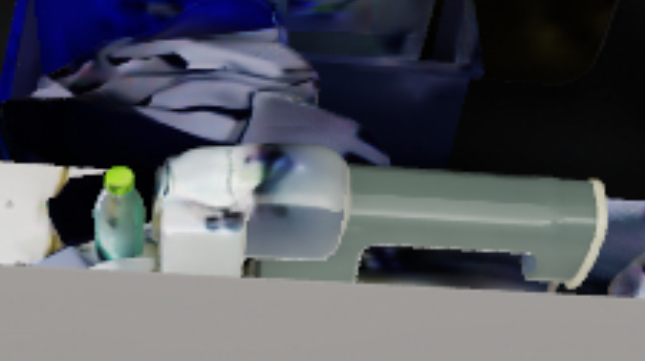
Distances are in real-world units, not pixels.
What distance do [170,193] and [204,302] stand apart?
857mm

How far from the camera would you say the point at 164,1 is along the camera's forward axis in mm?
2349

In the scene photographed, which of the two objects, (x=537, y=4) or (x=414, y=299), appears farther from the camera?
(x=537, y=4)

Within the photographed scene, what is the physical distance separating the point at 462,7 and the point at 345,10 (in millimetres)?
252

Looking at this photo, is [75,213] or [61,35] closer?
[75,213]

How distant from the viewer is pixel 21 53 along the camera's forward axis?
222.6cm

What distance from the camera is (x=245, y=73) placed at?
2.090 m

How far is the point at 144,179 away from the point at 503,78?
4.832ft

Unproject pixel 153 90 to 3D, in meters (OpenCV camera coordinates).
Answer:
(-0.270, -0.145, 2.113)

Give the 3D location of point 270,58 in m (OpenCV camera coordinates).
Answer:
(-0.084, -0.199, 2.145)

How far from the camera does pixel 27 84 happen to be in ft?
7.529

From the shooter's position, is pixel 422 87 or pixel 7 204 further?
pixel 422 87

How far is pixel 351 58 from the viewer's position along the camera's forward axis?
8.376ft

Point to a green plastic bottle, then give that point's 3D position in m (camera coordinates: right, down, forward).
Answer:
[110,210], at (-0.260, 0.037, 1.624)

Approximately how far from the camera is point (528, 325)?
0.698 metres

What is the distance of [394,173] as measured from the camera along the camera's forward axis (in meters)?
1.577

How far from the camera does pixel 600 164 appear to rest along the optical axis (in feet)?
9.880

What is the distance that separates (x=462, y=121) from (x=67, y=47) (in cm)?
102.3
